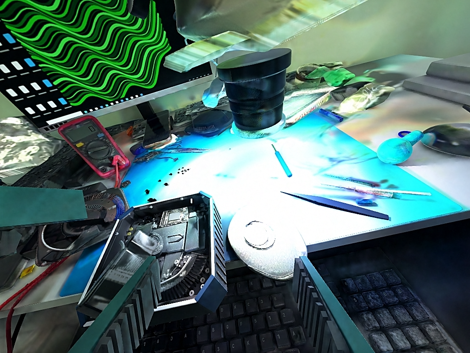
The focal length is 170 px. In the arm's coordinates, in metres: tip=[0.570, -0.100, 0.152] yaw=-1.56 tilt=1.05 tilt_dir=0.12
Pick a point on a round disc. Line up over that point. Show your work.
Round disc: at (271, 258)
Where the gripper would land: (261, 325)
Error right in the picture ≈ 0.028 m
Error up in the picture ≈ 0.038 m
Picture right, in the arm's axes = (cos(yaw), sin(yaw)) = (cos(-1.56), sin(-1.56)) = (0.011, -1.000)
Picture up, in the arm's axes = (-sin(yaw), cos(yaw)) = (1.000, 0.011)
Move = error right · picture right + error up · picture up = 0.028 · (0.011, -1.000) + 0.038 · (1.000, 0.011) = (0.038, -0.028) m
Target = tip + move = (0.570, -0.100) + (0.038, -0.028) = (0.608, -0.128) m
Length of the move = √(0.038² + (-0.028)²) = 0.047 m
Already lined up (within 0.02 m)? 0.047 ≥ 0.02, so no
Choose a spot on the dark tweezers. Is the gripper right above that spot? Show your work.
Dark tweezers: at (331, 203)
Where the gripper would land: (261, 325)
Error right in the picture ≈ 0.114 m
Error up in the picture ≈ 0.099 m
Picture right, in the arm's axes = (cos(yaw), sin(yaw)) = (cos(-1.56), sin(-1.56)) = (0.011, -1.000)
Picture up, in the arm's axes = (-sin(yaw), cos(yaw)) = (1.000, 0.011)
Move = error right · picture right + error up · picture up = 0.114 · (0.011, -1.000) + 0.099 · (1.000, 0.011) = (0.100, -0.113) m
Target = tip + move = (0.570, -0.100) + (0.100, -0.113) = (0.670, -0.213) m
Length of the move = √(0.100² + (-0.113)²) = 0.151 m
Lined up (within 0.02 m)? 0.151 ≥ 0.02, so no
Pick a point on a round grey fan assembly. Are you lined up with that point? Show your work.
Round grey fan assembly: at (49, 255)
Where the gripper would land: (261, 325)
Error right in the picture ≈ -0.255 m
Error up in the picture ≈ 0.057 m
Picture right, in the arm's axes = (cos(yaw), sin(yaw)) = (cos(-1.56), sin(-1.56)) = (0.011, -1.000)
Picture up, in the arm's axes = (-sin(yaw), cos(yaw)) = (1.000, 0.011)
Move = error right · picture right + error up · picture up = -0.255 · (0.011, -1.000) + 0.057 · (1.000, 0.011) = (0.054, 0.256) m
Target = tip + move = (0.570, -0.100) + (0.054, 0.256) = (0.624, 0.156) m
Length of the move = √(0.054² + 0.256²) = 0.262 m
Lined up (within 0.02 m)? 0.262 ≥ 0.02, so no
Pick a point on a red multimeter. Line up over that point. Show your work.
Red multimeter: at (100, 161)
Where the gripper would land: (261, 325)
Error right in the picture ≈ -0.296 m
Error up in the picture ≈ 0.249 m
Picture right, in the arm's axes = (cos(yaw), sin(yaw)) = (cos(-1.56), sin(-1.56)) = (0.011, -1.000)
Picture up, in the arm's axes = (-sin(yaw), cos(yaw)) = (1.000, 0.011)
Move = error right · picture right + error up · picture up = -0.296 · (0.011, -1.000) + 0.249 · (1.000, 0.011) = (0.246, 0.299) m
Target = tip + move = (0.570, -0.100) + (0.246, 0.299) = (0.816, 0.199) m
Length of the move = √(0.246² + 0.299²) = 0.387 m
Already lined up (within 0.02 m)? 0.387 ≥ 0.02, so no
